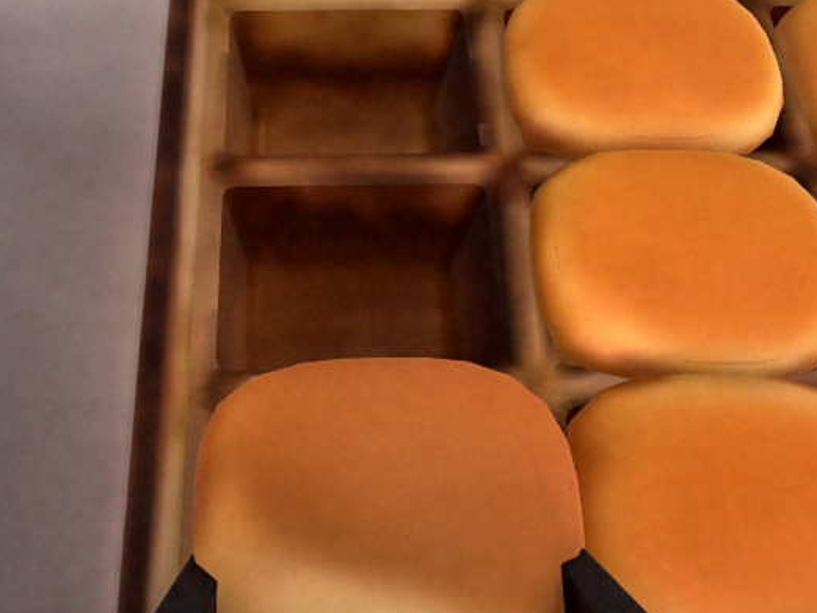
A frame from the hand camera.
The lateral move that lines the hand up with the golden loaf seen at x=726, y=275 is 6.6 cm right.
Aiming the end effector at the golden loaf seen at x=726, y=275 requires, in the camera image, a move up.
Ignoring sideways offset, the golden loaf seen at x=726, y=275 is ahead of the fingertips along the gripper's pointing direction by 3.8 cm.
